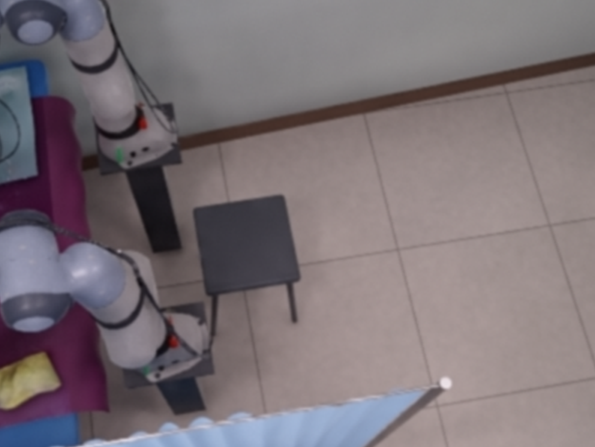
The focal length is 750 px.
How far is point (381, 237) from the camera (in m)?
2.840
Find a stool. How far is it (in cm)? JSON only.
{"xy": [228, 254], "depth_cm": 232.3}
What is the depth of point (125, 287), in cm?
141.6
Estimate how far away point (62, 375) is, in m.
1.889
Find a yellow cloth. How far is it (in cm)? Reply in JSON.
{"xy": [41, 377], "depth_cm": 185.1}
